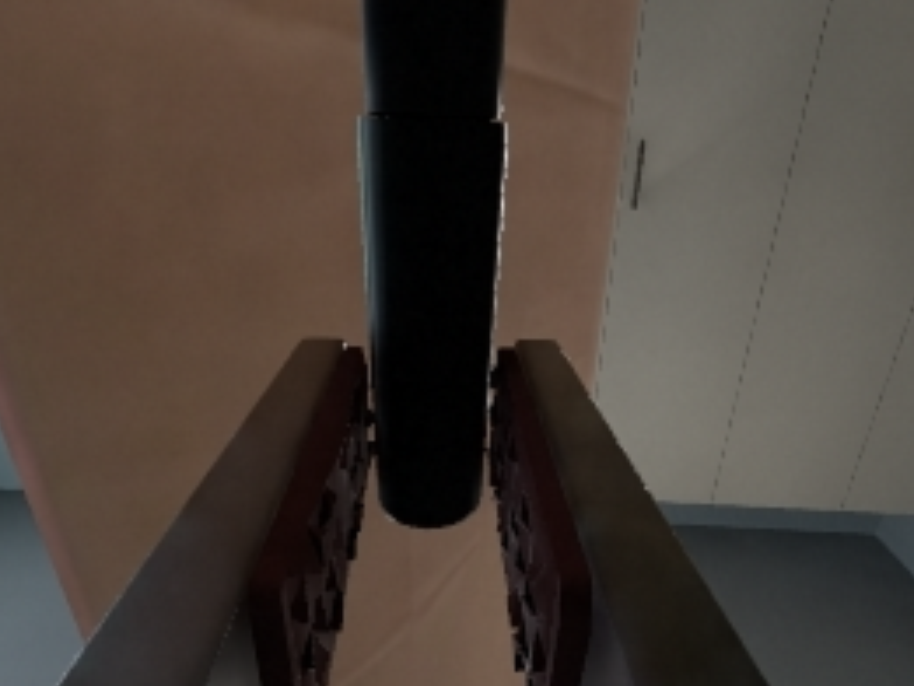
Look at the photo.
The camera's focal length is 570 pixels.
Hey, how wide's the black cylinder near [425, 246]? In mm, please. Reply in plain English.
I'd put it at 14 mm.
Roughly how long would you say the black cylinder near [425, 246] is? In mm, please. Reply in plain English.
I'd guess 45 mm.
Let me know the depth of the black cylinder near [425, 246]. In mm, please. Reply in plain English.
55 mm from the camera.
